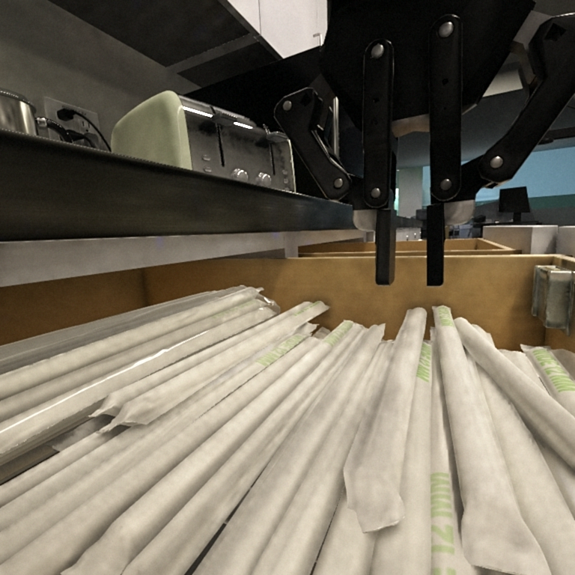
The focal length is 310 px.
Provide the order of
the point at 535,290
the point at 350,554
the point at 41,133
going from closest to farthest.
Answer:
the point at 350,554
the point at 535,290
the point at 41,133

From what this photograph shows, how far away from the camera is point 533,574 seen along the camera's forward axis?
0.066 meters

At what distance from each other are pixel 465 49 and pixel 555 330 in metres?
0.211

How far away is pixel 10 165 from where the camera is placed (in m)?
0.114

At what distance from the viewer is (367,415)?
0.123m

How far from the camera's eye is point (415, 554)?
76 mm

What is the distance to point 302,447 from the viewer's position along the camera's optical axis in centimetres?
11.5

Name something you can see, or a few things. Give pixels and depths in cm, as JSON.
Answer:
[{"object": "wrapped straw", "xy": [364, 469], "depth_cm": 9.2}]

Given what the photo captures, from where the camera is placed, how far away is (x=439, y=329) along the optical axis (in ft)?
0.696

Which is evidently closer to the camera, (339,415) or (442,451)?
(442,451)

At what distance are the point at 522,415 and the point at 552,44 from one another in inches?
5.59

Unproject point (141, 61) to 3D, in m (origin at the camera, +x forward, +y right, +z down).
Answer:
(0.830, -0.397, -0.614)

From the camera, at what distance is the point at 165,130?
44.4 cm

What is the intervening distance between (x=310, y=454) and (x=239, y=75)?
857mm

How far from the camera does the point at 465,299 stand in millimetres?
272

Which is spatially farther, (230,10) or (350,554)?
(230,10)

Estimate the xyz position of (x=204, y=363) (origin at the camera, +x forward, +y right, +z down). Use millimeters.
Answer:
(175, -48, 43)
